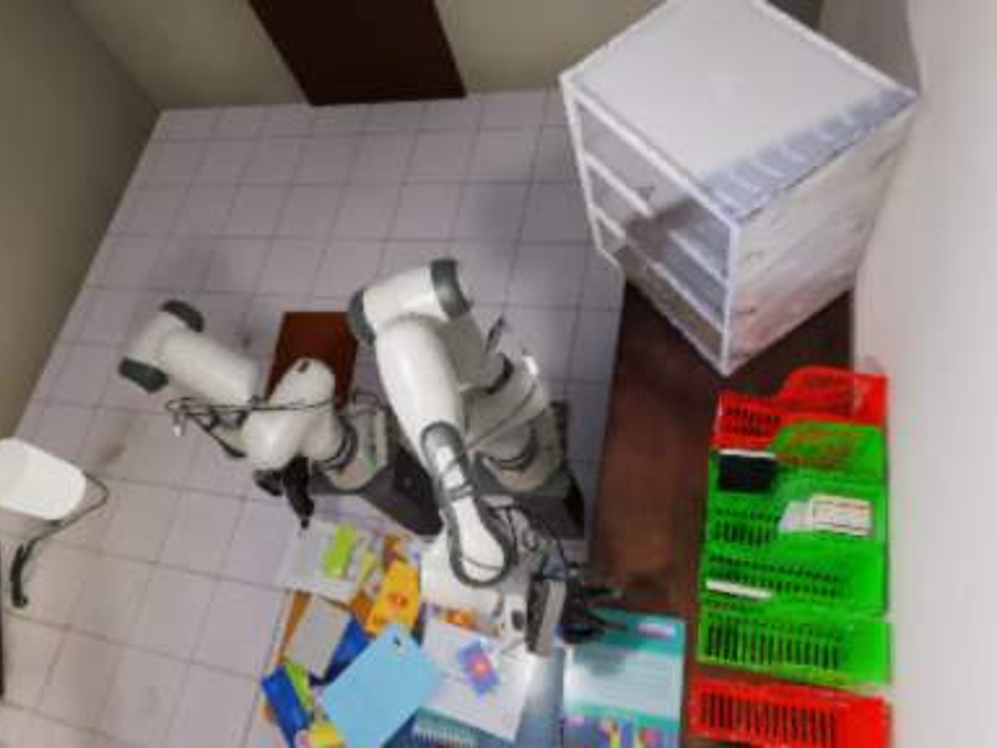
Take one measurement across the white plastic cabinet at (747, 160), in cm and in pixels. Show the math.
Actual size: about 65.9 cm
Edges: (620, 33), (859, 272)
Apparent size = sqrt((859 - 620)^2 + (272 - 33)^2) = 338 px
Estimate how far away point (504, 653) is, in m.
1.569
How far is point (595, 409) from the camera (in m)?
2.531
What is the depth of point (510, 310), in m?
2.793
